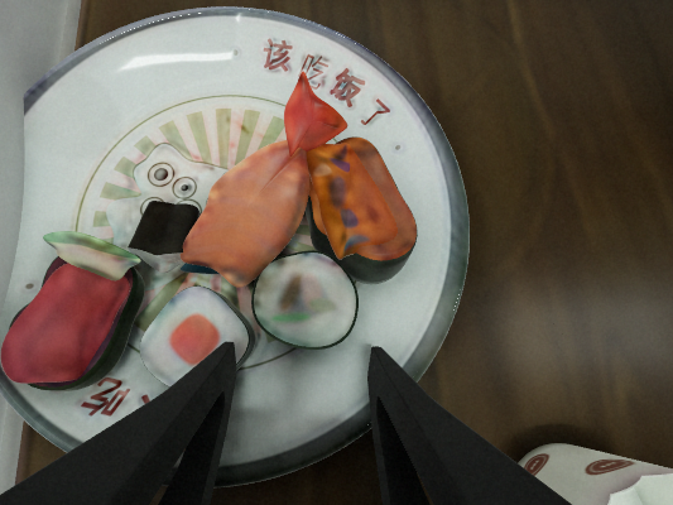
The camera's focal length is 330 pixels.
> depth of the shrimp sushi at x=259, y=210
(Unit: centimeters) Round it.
The shrimp sushi at x=259, y=210 sits about 11 centimeters away.
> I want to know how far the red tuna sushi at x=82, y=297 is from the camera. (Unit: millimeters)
The red tuna sushi at x=82, y=297 sits about 102 millimeters away.
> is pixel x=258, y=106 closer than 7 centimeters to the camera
no
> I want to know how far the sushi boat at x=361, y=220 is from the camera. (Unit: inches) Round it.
It's about 4 inches away.
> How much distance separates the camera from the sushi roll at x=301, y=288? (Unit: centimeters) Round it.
12 centimeters from the camera.
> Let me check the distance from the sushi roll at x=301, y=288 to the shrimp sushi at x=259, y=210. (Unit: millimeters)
About 31 millimeters apart.
